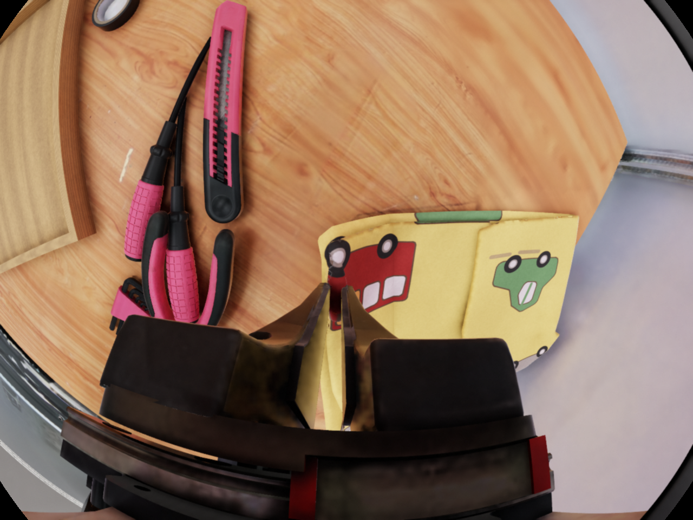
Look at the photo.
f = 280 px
Sideways move to line up with the wooden tray wall at (75,180), please.
=> Left by 19.9 centimetres
